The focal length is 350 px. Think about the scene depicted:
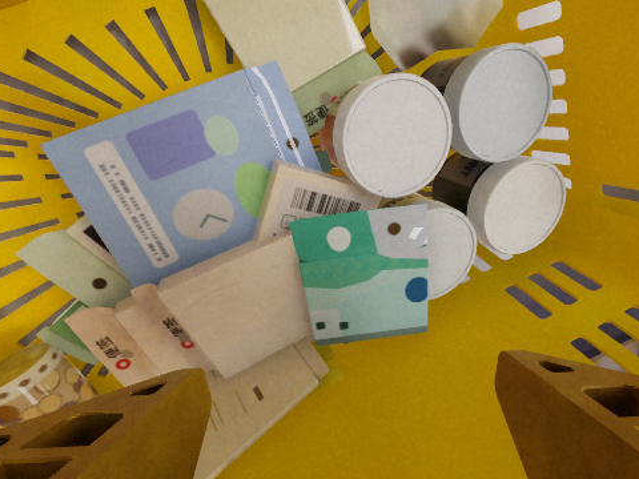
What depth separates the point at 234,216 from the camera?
17.4 centimetres

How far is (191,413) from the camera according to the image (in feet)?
0.27

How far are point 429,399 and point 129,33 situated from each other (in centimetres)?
22.1

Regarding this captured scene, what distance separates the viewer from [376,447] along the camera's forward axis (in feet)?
0.50

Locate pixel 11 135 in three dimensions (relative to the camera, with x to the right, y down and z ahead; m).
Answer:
(-0.142, -0.049, 0.173)

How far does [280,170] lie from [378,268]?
0.06m

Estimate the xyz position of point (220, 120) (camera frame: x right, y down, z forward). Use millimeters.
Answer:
(-45, -55, 163)

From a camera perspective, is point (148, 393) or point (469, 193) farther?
point (469, 193)

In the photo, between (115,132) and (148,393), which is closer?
(148,393)

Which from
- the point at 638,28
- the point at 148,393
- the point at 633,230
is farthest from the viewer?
the point at 633,230

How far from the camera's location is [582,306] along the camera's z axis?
16.6 centimetres

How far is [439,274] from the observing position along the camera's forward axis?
184mm

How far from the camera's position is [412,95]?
0.15 m

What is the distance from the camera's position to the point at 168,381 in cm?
8.1

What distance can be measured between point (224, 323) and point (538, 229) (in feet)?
0.59

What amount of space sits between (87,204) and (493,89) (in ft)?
0.63

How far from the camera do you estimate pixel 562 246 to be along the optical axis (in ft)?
0.65
